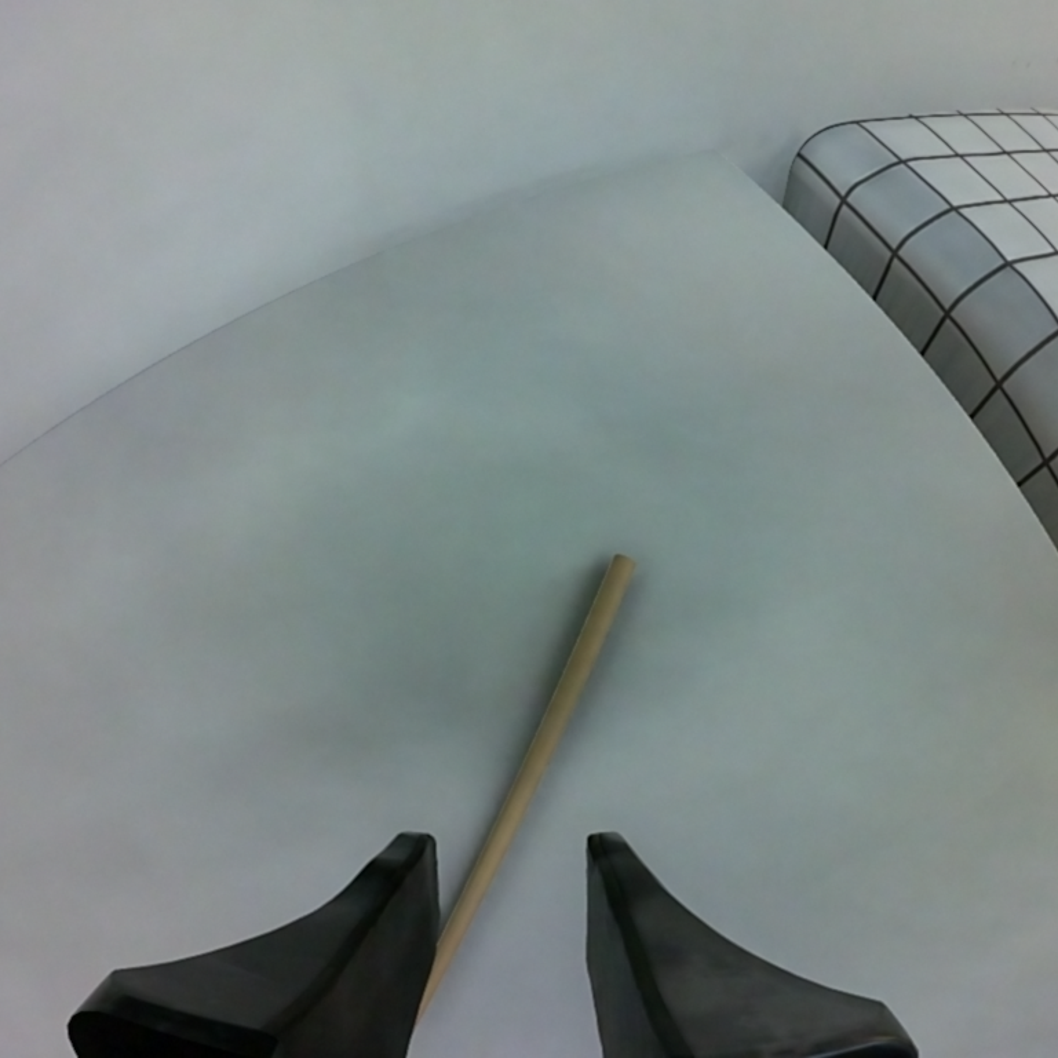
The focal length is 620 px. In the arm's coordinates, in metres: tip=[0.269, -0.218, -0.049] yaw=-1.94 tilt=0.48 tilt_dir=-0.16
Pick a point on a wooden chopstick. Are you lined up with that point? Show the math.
Wooden chopstick: pixel (583, 648)
Going straight down, the gripper lands at: (538, 848)
Gap right in the picture ~ 0.012 m
Gap up in the picture ~ 0.053 m
Picture right, in the arm's axes = (cos(yaw), sin(yaw)) = (cos(-1.94), sin(-1.94)) = (-0.361, -0.933)
Picture up, in the arm's axes = (-sin(yaw), cos(yaw)) = (0.933, -0.361)
Move = gap right * picture right + gap up * picture up = 0.012 * (-0.361, -0.933) + 0.053 * (0.933, -0.361) = (0.045, -0.030) m
Goal = tip + move = (0.269, -0.218) + (0.045, -0.030) = (0.314, -0.248) m
Distance to move = sqrt(0.045**2 + (-0.030)**2) = 0.054 m
Lined up (within 0.02 m)? 0.054 >= 0.02, so no
